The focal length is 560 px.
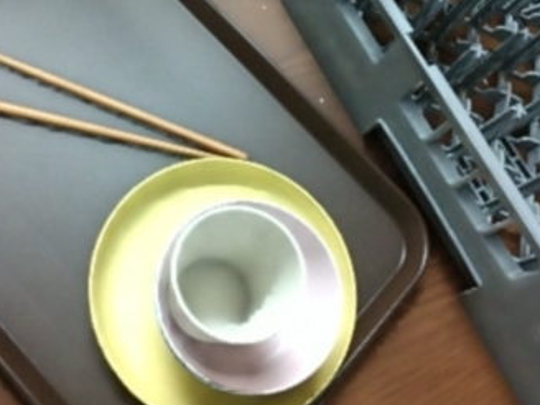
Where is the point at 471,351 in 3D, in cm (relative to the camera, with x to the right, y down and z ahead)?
(15.5, 11.5, 45.5)

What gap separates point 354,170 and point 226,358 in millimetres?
187

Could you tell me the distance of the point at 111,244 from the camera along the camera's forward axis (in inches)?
15.06

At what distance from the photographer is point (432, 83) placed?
0.402 m

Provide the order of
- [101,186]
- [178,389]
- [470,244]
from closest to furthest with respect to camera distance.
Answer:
[178,389] < [101,186] < [470,244]

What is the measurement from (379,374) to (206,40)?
11.76 inches

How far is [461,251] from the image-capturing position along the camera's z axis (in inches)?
17.22

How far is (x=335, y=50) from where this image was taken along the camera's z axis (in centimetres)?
47.6

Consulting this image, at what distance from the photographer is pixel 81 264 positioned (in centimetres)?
38.0

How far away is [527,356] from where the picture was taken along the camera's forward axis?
42.6 cm

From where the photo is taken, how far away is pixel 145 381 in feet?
1.194

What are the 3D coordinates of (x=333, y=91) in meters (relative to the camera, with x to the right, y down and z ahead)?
(0.055, -0.098, 0.499)

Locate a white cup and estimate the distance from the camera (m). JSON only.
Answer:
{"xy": [252, 265], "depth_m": 0.372}

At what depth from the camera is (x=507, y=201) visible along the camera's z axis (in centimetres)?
38.7

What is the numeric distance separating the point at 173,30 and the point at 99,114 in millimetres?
102

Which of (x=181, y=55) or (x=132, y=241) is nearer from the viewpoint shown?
(x=132, y=241)

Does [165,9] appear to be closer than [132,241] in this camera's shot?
No

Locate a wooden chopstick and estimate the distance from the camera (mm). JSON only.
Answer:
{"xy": [206, 142], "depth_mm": 430}

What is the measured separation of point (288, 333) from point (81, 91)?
9.19 inches
